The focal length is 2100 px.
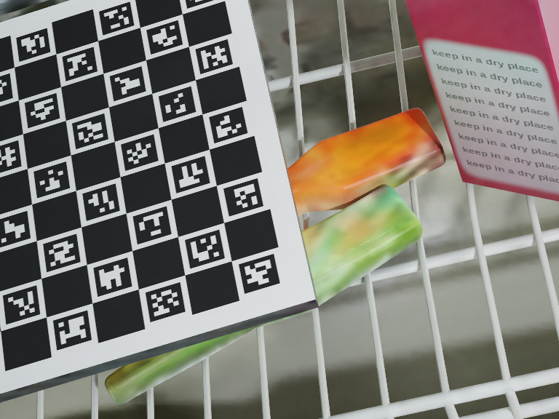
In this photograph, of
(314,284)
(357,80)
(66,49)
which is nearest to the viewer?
(314,284)

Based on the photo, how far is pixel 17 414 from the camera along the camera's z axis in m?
1.396

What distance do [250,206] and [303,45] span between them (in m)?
0.311

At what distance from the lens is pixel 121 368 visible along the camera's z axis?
2.900 feet

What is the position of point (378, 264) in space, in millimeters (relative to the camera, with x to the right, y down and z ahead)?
(42, 23, 895)

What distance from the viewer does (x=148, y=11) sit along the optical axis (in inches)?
37.16

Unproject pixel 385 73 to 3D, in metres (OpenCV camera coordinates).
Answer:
(0.060, -0.077, 1.182)

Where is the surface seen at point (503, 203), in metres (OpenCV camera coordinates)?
(0.135, -0.004, 1.269)

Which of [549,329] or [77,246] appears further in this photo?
[549,329]

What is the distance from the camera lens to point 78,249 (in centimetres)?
87.6

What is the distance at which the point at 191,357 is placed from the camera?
0.885 meters

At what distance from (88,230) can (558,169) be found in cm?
19.8

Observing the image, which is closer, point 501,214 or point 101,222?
point 101,222

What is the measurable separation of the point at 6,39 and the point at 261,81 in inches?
5.14

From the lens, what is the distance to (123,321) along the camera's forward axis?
84.9 centimetres

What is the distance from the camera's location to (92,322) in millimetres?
853

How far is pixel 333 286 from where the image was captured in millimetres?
888

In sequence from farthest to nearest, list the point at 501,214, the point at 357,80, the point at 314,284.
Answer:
the point at 501,214 > the point at 357,80 > the point at 314,284

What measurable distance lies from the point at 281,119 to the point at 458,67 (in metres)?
0.361

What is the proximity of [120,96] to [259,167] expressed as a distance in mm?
81

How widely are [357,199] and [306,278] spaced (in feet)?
0.297

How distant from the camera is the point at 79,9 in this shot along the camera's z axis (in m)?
0.956
